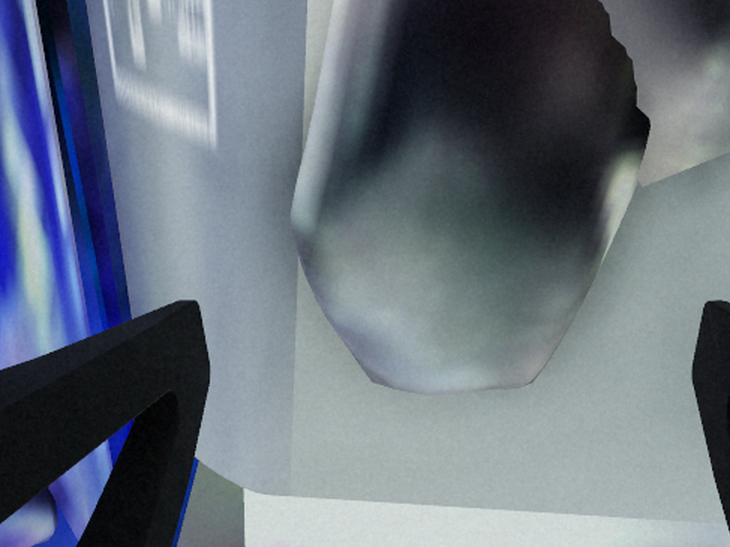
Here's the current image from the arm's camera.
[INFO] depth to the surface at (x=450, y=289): 12.0 centimeters.
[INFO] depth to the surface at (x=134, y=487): 10.6 centimeters.
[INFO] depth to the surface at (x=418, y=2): 10.1 centimeters.
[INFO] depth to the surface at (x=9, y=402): 7.4 centimeters.
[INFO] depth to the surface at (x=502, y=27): 10.1 centimeters.
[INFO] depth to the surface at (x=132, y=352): 9.6 centimeters.
